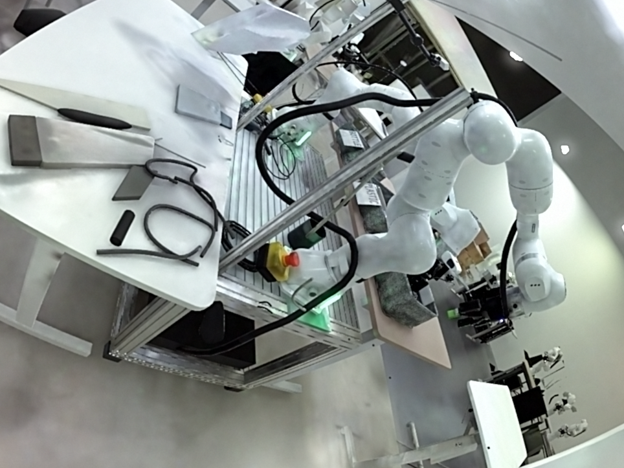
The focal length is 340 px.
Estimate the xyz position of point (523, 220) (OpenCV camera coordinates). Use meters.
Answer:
(0.547, -0.037, 0.759)

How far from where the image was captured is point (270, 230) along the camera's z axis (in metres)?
0.61

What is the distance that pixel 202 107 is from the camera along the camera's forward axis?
2.775 feet

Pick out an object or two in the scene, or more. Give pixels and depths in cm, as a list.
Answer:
- pale pointed slab (37, 96): 43.4 cm
- black tapered rod (70, 113): 47.7 cm
- grey basket (392, 305): 99.4 cm
- white angular slab (264, 21): 103.7 cm
- grey rectangular slab (199, 106): 83.2 cm
- emergency stop button (274, 270): 82.8 cm

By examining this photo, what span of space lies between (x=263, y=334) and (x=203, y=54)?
1.43 meters

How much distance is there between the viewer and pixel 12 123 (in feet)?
1.21

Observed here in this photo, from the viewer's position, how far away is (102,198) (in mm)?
486

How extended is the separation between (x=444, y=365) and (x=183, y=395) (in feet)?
3.56

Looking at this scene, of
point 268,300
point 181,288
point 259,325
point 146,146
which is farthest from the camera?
point 259,325

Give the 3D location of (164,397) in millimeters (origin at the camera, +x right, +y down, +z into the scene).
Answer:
(-599, 663, 1179)

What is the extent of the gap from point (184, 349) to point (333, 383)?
4.175 feet

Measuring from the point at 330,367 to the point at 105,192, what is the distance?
1942mm

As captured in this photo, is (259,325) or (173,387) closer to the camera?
(173,387)

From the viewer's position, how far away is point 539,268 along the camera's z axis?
27.58 inches

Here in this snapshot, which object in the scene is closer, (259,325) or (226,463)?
(226,463)

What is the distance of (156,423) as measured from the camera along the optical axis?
42.77 inches

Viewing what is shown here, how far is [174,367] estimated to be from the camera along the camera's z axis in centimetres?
112.5

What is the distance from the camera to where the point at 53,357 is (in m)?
0.90
